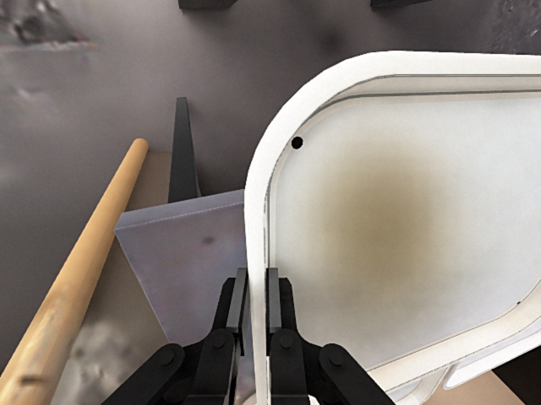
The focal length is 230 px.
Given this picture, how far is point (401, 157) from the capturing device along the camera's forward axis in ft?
0.478

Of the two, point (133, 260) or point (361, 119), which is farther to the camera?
point (133, 260)

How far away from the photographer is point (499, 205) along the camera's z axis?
0.206 metres

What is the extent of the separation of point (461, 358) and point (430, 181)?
0.302m

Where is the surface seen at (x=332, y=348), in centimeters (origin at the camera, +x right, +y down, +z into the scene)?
(2.4, 5.6, 8.9)

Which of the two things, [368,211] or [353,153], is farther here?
[368,211]

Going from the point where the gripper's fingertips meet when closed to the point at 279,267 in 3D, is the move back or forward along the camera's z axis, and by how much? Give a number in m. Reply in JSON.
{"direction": "forward", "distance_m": 0.029}

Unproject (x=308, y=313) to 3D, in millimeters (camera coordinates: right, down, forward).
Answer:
(32, 93, 193)

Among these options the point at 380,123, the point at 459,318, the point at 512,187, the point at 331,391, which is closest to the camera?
the point at 331,391

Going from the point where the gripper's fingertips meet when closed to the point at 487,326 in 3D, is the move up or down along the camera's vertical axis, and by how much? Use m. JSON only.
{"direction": "down", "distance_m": 0.135}

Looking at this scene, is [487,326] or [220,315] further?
[487,326]

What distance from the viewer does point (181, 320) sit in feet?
0.702

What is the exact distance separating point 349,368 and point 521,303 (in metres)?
0.447

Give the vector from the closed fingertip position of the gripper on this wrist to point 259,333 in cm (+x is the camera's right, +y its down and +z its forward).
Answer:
(0.0, 3.4, 1.6)

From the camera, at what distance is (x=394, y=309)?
9.30 inches

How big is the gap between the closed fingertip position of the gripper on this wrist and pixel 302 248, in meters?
0.043

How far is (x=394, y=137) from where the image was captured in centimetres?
13.7

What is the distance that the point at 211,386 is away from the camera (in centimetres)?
7.8

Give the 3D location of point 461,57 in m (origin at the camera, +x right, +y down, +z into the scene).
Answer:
(0.082, -0.062, 0.098)

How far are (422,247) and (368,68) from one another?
0.171 meters

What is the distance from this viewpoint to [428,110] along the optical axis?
135mm

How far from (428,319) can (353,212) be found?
0.221m

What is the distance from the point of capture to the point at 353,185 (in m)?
0.144

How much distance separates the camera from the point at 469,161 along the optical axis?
0.548 ft

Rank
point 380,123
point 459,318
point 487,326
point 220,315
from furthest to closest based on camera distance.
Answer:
point 487,326
point 459,318
point 380,123
point 220,315

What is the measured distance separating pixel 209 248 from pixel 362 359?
23.0 cm

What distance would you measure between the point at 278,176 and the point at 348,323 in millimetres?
177
